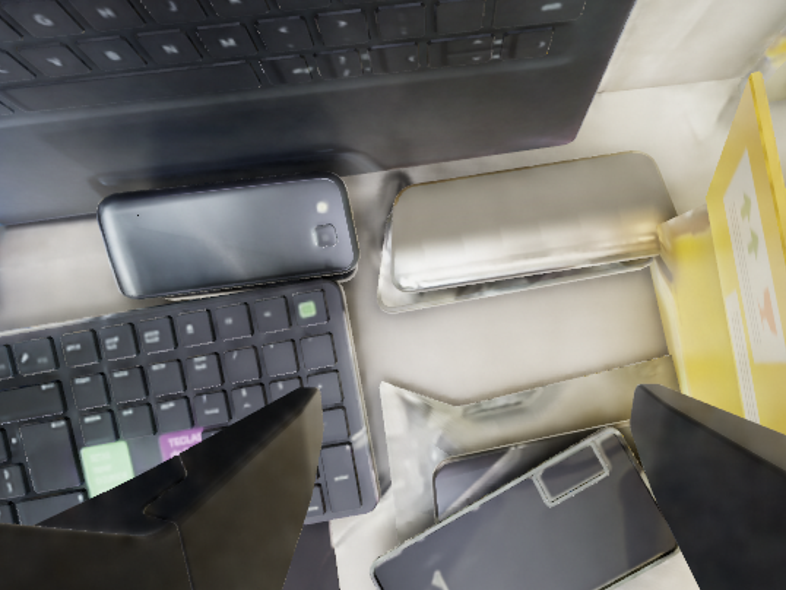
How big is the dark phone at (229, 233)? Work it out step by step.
True size ≈ 12.7 cm
Edges: (105, 249), (353, 218)
Size in the image = √((353 - 105)² + (249 - 218)²) = 250 px
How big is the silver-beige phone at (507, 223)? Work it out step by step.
True size ≈ 14.7 cm
Edges: (391, 241), (671, 198)
Size in the image = √((671 - 391)² + (241 - 198)²) = 283 px
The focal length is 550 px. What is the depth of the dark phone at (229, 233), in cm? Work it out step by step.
Distance = focal length × true size / size in the image = 550 × 12.7 / 250 = 27.9 cm
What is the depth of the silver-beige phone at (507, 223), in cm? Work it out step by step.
Distance = focal length × true size / size in the image = 550 × 14.7 / 283 = 28.6 cm
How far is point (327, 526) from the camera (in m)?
0.298
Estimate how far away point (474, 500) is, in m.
0.281
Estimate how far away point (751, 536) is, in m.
0.074
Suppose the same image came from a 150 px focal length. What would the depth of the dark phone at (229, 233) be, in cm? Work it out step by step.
Distance = focal length × true size / size in the image = 150 × 12.7 / 250 = 7.6 cm
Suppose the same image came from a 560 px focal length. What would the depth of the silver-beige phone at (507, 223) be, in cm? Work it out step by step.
Distance = focal length × true size / size in the image = 560 × 14.7 / 283 = 29.1 cm
